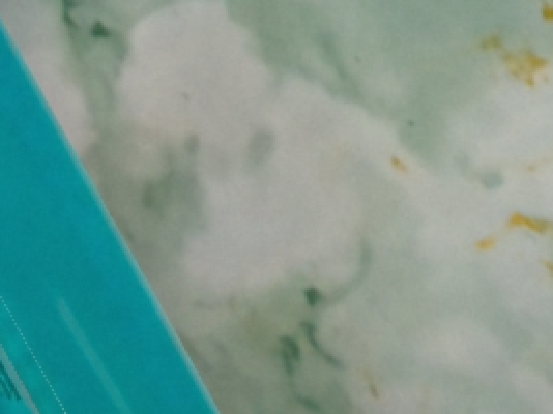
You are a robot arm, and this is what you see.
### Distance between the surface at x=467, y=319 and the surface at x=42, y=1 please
10cm

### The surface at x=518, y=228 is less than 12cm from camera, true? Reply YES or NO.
NO

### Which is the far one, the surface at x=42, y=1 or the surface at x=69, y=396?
The surface at x=42, y=1

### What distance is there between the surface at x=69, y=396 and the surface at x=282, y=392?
11cm

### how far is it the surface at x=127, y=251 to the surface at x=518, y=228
12cm

